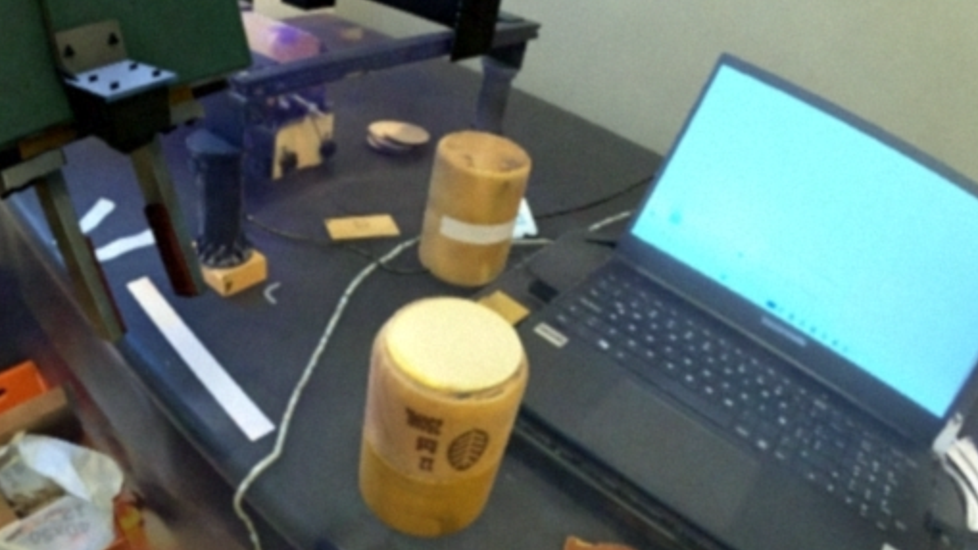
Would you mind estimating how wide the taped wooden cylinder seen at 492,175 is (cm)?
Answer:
Approx. 8.1 cm
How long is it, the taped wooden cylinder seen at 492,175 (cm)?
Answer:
Approx. 14.0 cm
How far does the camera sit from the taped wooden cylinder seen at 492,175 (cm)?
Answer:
Approx. 54.5 cm
